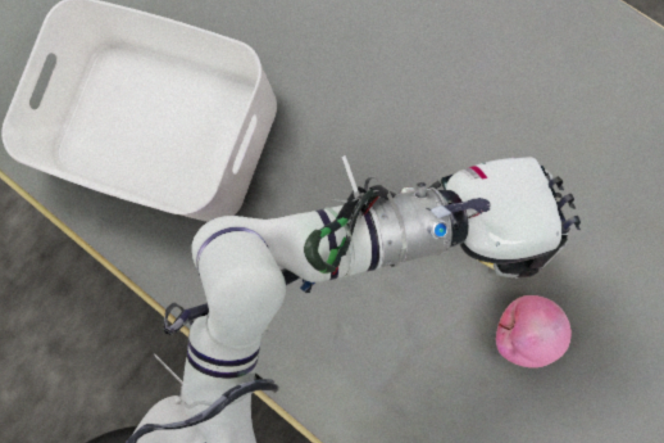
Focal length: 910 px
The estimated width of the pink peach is 77 mm.
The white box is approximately 290 mm in width.
